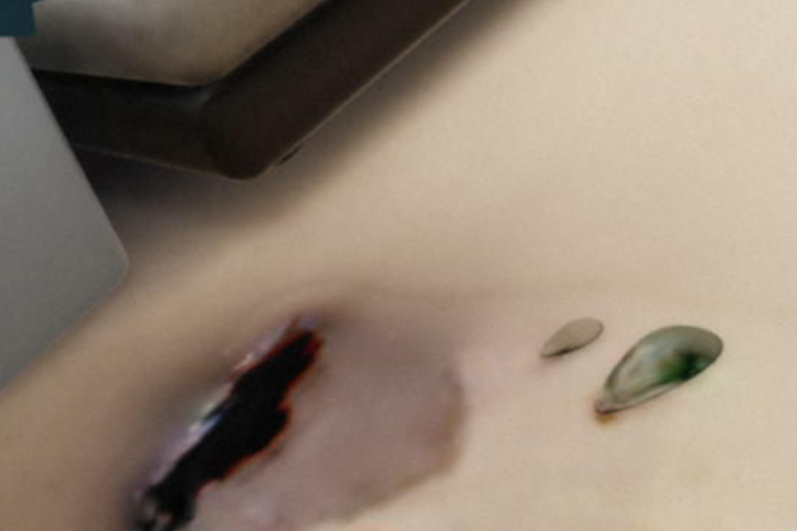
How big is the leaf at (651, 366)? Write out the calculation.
Physical size: about 6.5 cm
Edges: (595, 398), (711, 332)
Size in pixels = sqrt((711 - 595)^2 + (398 - 332)^2) = 133 px
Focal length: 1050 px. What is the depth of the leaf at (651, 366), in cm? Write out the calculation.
Distance = focal length * physical size / size in pixels = 1050 * 6.5 / 133 = 51.3 cm
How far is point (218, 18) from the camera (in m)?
0.672
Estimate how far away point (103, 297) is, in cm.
75.3
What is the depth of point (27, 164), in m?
0.680
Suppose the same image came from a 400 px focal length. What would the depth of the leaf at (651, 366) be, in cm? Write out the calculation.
Distance = focal length * physical size / size in pixels = 400 * 6.5 / 133 = 19.5 cm
